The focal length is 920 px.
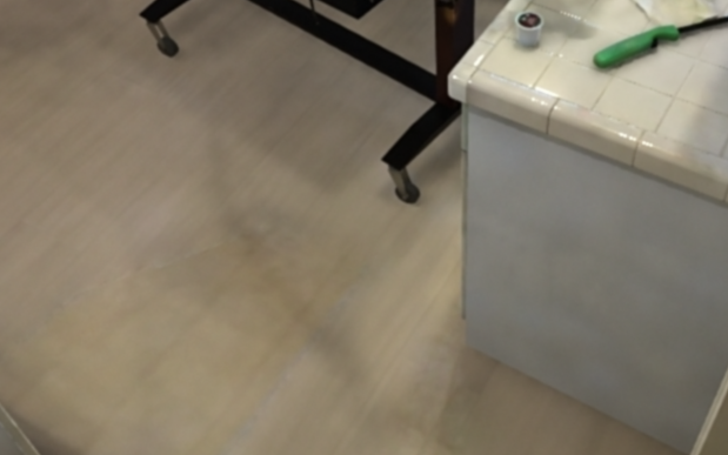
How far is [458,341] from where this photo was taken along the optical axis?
91.49 inches

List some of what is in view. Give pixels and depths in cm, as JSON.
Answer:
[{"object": "green handled gas lighter", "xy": [625, 49], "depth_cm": 155.4}]

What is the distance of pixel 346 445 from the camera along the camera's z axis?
2186mm

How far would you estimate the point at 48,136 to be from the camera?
2.873 m

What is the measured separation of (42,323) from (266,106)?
911 millimetres

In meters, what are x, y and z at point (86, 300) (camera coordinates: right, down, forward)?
(-0.718, 0.184, 2.493)

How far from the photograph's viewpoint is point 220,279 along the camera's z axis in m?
2.499

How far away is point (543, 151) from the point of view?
1.624 metres

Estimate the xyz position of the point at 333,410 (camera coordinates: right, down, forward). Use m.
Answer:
(-0.068, 0.430, 2.241)

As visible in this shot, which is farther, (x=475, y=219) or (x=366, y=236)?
(x=366, y=236)

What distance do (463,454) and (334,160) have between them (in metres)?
0.974

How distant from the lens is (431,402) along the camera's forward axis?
2.231m

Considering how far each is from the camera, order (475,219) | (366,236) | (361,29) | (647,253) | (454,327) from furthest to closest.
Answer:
(361,29), (366,236), (454,327), (475,219), (647,253)

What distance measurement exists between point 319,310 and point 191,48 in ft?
3.765

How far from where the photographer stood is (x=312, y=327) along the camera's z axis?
7.824 ft

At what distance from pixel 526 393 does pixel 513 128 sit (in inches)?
32.89

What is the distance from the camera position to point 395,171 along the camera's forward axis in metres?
2.504

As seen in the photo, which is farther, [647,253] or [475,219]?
[475,219]
